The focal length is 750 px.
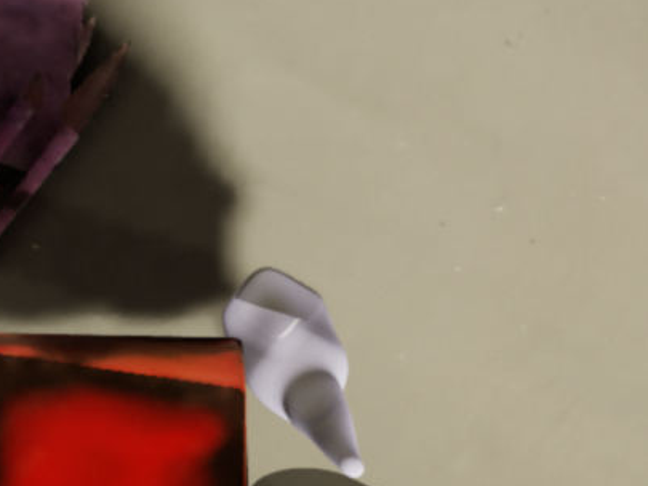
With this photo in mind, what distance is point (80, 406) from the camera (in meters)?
0.106

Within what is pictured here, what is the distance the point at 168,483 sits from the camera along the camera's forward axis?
10.6 centimetres

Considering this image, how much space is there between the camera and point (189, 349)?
11.5cm

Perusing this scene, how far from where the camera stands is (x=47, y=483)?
0.344 feet

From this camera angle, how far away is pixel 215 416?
0.347 ft

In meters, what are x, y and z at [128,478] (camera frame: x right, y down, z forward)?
(-0.029, 0.035, 0.106)

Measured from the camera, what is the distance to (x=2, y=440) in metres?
0.105

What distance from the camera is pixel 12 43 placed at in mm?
222

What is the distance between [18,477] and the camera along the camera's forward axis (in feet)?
0.343
